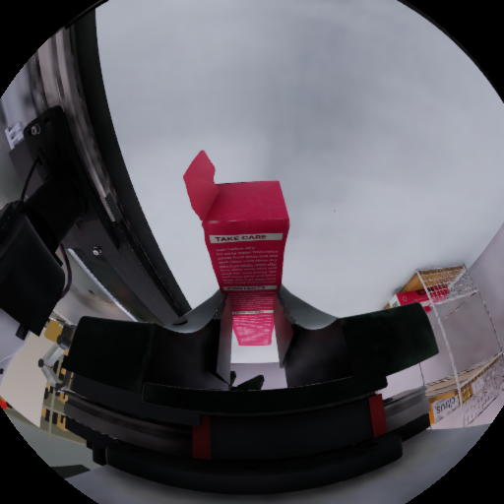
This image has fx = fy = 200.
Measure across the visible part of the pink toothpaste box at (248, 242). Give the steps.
Physical size ≈ 3.6 cm
Edges: (209, 256), (289, 229)
Apparent size = √((289 − 209)² + (256 − 229)²) = 84 px
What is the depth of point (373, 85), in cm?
10.7
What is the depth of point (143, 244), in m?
0.267
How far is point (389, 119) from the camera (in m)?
0.128
